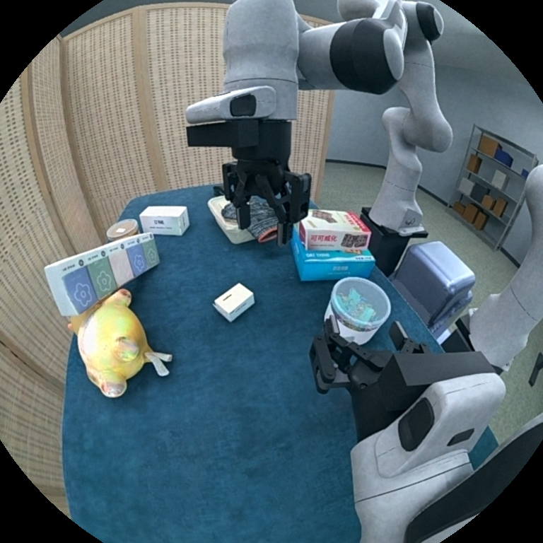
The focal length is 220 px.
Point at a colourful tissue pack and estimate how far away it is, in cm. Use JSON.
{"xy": [90, 280], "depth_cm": 24.5}
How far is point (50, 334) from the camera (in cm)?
53.5
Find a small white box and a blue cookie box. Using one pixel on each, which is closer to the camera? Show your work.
Small white box: pixel (235, 304), depth: about 35.8 cm
Blue cookie box: pixel (324, 267), depth: about 42.6 cm
Depths: 35.8 < 42.6
Closer: small white box
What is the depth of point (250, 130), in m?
0.169
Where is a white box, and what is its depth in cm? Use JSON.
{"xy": [179, 220], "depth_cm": 51.5}
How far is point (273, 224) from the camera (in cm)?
47.2
